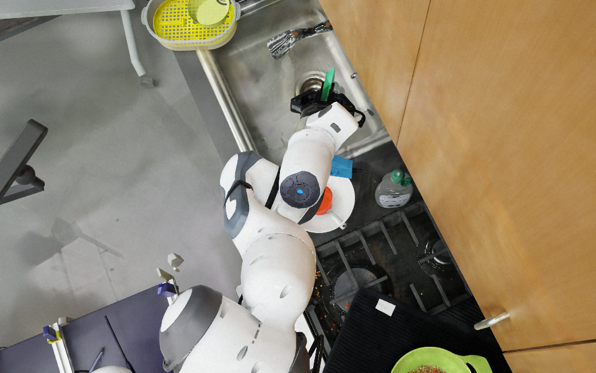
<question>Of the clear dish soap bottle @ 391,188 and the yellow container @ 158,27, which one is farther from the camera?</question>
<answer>For the yellow container @ 158,27 versus the clear dish soap bottle @ 391,188, the deeper object is the yellow container.</answer>
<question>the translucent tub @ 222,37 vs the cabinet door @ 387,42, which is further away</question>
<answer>Of the translucent tub @ 222,37 and the cabinet door @ 387,42, the one sitting further away is the translucent tub.</answer>
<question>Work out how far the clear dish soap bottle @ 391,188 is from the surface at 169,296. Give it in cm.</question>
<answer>The distance separating the clear dish soap bottle @ 391,188 and the surface at 169,296 is roughly 56 centimeters.</answer>
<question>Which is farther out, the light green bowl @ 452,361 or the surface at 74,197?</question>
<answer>As for the light green bowl @ 452,361 and the surface at 74,197, the farther away is the surface at 74,197.</answer>
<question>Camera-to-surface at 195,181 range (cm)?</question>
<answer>The surface at 195,181 appears at a camera distance of 263 centimeters.</answer>
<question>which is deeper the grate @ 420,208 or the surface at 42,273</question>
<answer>Given the grate @ 420,208 and the surface at 42,273, the farther one from the lens is the surface at 42,273.</answer>
